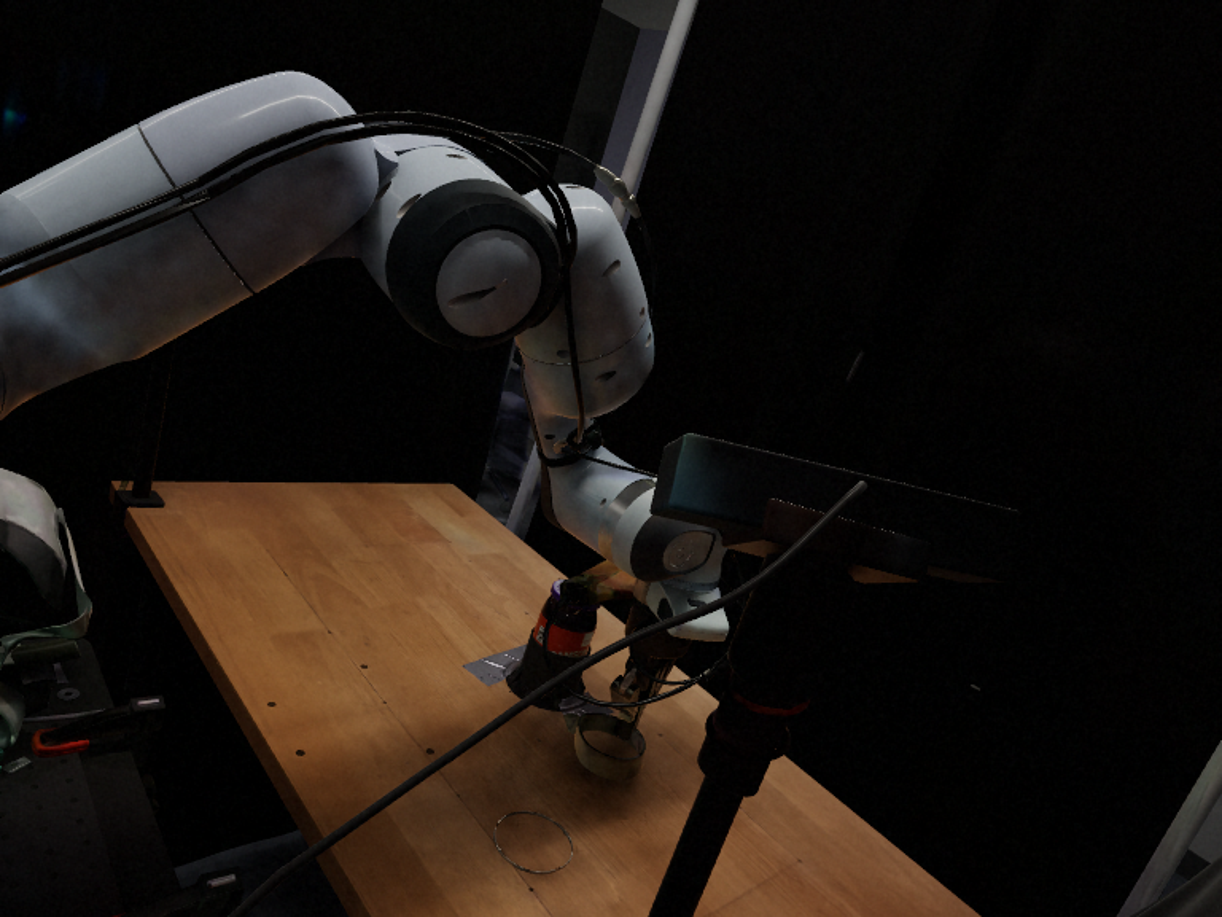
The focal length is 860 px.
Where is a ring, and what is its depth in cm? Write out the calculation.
Position in the image: (602, 769)
Opposite edges: (574, 746), (645, 746)
Apparent span = 645 - 574 = 71 px
Physical span ≈ 8.4 cm
Depth = focal length * physical span / apparent span = 860 * 8.4 / 71 = 101.7 cm
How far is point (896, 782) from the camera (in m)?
1.287
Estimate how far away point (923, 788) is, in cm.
125.7
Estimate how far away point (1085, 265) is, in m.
1.127
